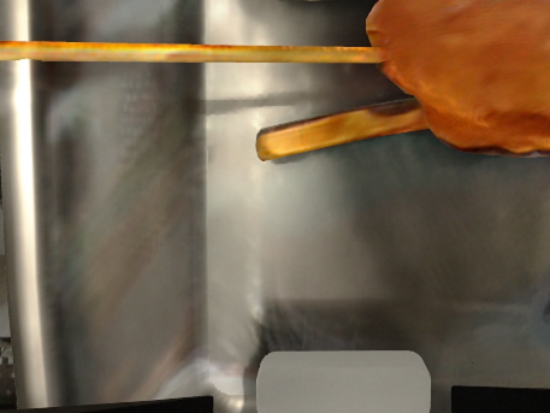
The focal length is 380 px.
Operator: So how far away from us is the surface at (51, 77) in this picture, in meters? No need to be exact.
Robot: 0.09 m
Operator: What depth does the camera see the surface at (508, 369) at, in meters? No need to be exact.
Robot: 0.13 m
Operator: How far is the surface at (82, 289) from me, looking through this camera, in meters? No need to be exact.
Robot: 0.10 m
Operator: Length of the straight line joining the skewer at (166, 52) and the light grey block at (314, 385), in meters? No need to be exact.
Robot: 0.11 m
Operator: Depth reading at the light grey block at (314, 385), in meters? No need to be exact.
Robot: 0.13 m
